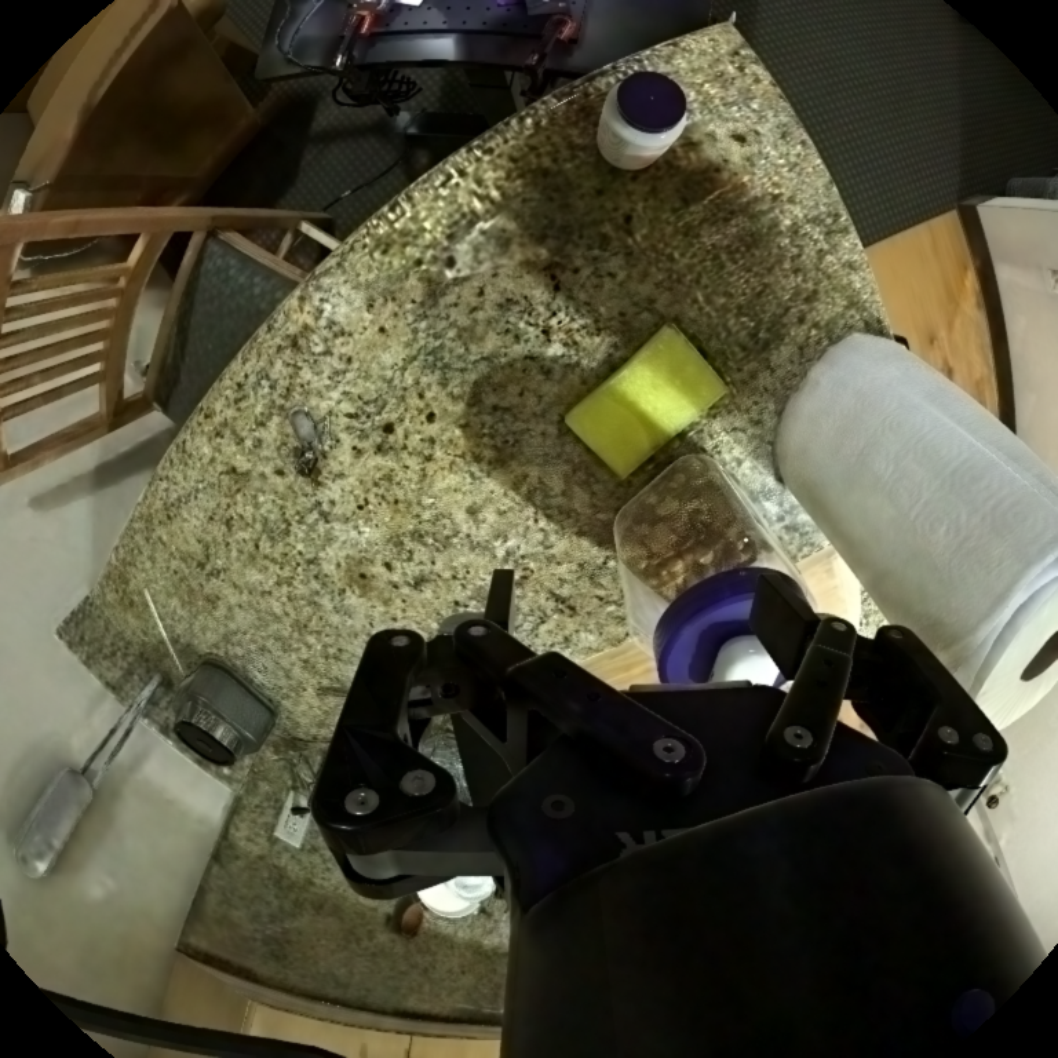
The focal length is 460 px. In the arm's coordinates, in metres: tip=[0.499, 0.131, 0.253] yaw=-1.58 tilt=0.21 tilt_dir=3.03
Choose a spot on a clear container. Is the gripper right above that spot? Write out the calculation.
Clear container: pixel (661, 529)
Where the gripper would land: (597, 408)
Offset right in the picture ≈ 0.050 m
Offset up in the picture ≈ -0.072 m
Picture right, in the arm's axes = (cos(yaw), sin(yaw)) = (cos(-1.58), sin(-1.58)) = (-0.009, -1.000)
Picture up, in the arm's axes = (-sin(yaw), cos(yaw)) = (1.000, -0.009)
Move = offset right * picture right + offset up * picture up = 0.050 * (-0.009, -1.000) + (-0.072) * (1.000, -0.009) = (-0.072, -0.049) m
New position = tip + move = (0.499, 0.131) + (-0.072, -0.049) = (0.427, 0.082) m
Distance to move = sqrt((-0.072)^2 + (-0.049)^2) = 0.087 m
Lined up (within 0.02 m)? 0.087 >= 0.02, so no
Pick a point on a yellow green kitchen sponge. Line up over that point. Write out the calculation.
Yellow green kitchen sponge: pixel (620, 411)
Where the gripper would land: (597, 408)
Offset right in the picture ≈ 0.019 m
Offset up in the picture ≈ -0.001 m
Picture right, in the arm's axes = (cos(yaw), sin(yaw)) = (cos(-1.58), sin(-1.58)) = (-0.009, -1.000)
Picture up, in the arm's axes = (-sin(yaw), cos(yaw)) = (1.000, -0.009)
Move = offset right * picture right + offset up * picture up = 0.019 * (-0.009, -1.000) + (-0.001) * (1.000, -0.009) = (-0.001, -0.019) m
New position = tip + move = (0.499, 0.131) + (-0.001, -0.019) = (0.498, 0.112) m
Distance to move = sqrt((-0.001)^2 + (-0.019)^2) = 0.019 m
Lined up already (within 0.02 m)? 0.019 < 0.02, so yes
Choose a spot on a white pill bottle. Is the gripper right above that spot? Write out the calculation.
White pill bottle: pixel (616, 132)
Where the gripper would land: (597, 408)
Offset right in the picture ≈ 0.001 m
Offset up in the picture ≈ 0.196 m
Picture right, in the arm's axes = (cos(yaw), sin(yaw)) = (cos(-1.58), sin(-1.58)) = (-0.009, -1.000)
Picture up, in the arm's axes = (-sin(yaw), cos(yaw)) = (1.000, -0.009)
Move = offset right * picture right + offset up * picture up = 0.001 * (-0.009, -1.000) + 0.196 * (1.000, -0.009) = (0.196, -0.003) m
New position = tip + move = (0.499, 0.131) + (0.196, -0.003) = (0.695, 0.128) m
Distance to move = sqrt(0.196^2 + (-0.003)^2) = 0.196 m
Lined up (within 0.02 m)? 0.196 >= 0.02, so no
